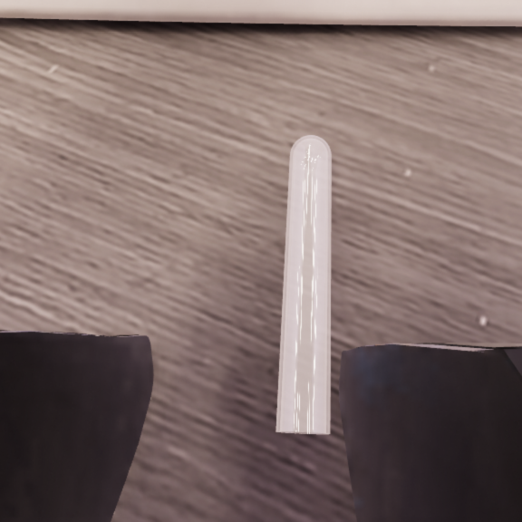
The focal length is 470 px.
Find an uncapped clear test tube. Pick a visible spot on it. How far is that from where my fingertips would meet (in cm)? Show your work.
Where the fingertips would meet: at (243, 336), depth ~ 8.4 cm
Uncapped clear test tube: at (303, 409), depth ~ 10.0 cm
Forward = object depth - fingertip depth = 10.0 - 8.4 = 1.6 cm
Right of the fingertips ~ 1.1 cm
Down from the fingertips ~ 1.8 cm
Straight-line distance = sqrt(forward**2 + right**2 + down**2) = sqrt(1.6**2 + 1.1**2 + 1.8**2) = 2.6 cm
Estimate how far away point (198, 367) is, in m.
0.12
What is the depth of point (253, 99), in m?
0.15
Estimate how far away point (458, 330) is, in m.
0.12
